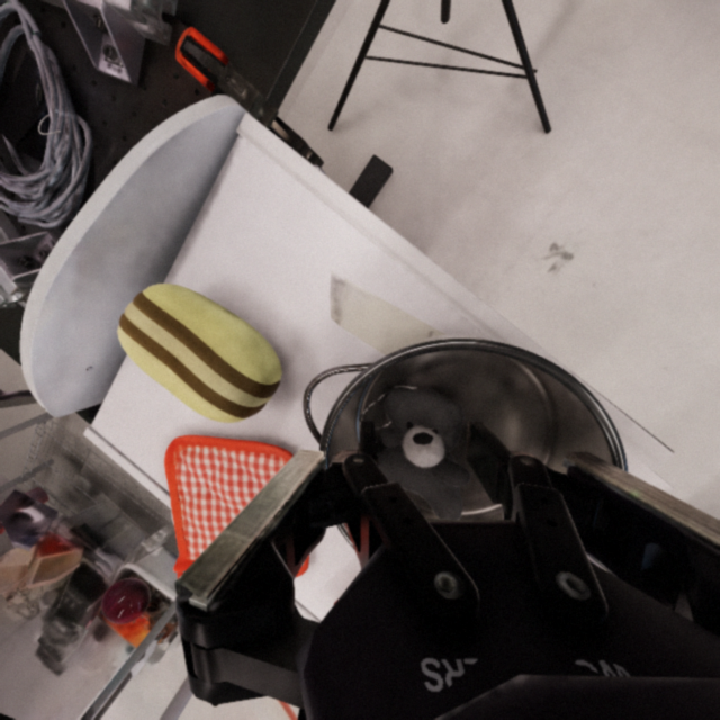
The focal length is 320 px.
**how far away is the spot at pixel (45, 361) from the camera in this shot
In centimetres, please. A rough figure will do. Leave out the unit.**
19

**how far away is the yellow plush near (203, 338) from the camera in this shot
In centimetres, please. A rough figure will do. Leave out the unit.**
16

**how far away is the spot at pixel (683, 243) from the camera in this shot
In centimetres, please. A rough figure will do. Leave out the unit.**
80

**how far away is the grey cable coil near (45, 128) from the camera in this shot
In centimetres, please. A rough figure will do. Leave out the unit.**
31

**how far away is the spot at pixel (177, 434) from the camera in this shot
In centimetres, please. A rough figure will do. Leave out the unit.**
23

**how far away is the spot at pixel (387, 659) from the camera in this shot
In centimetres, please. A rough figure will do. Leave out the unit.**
6

